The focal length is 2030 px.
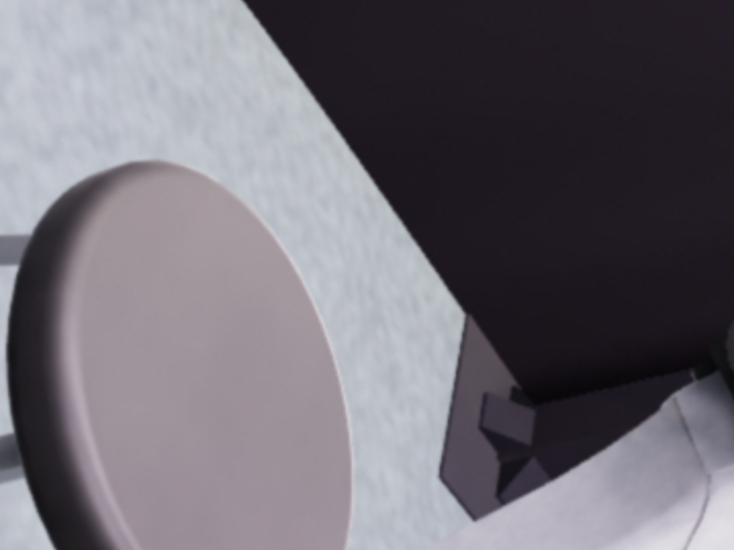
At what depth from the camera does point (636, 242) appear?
2569mm

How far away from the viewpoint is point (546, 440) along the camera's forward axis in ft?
8.676

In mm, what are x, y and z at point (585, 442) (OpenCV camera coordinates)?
(281, 216, 2616)

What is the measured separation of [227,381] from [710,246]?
1.317 metres

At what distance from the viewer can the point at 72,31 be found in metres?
2.066

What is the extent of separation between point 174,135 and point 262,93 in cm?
22.1

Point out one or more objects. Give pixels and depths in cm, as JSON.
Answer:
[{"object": "stool", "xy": [180, 287], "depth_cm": 132.3}]

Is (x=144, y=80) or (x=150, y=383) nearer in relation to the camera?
(x=150, y=383)

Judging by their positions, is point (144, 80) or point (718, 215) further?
point (718, 215)

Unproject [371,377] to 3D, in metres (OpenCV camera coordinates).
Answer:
(0.005, 0.123, 2.438)

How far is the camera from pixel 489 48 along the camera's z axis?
7.849ft

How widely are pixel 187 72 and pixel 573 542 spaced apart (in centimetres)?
166.7

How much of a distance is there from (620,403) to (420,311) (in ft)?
0.937

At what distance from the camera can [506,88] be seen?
2425 millimetres

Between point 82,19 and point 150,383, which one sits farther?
point 82,19

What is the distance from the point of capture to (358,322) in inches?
96.28

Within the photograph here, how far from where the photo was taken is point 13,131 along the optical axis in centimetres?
193.5

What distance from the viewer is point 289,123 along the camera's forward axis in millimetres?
2419
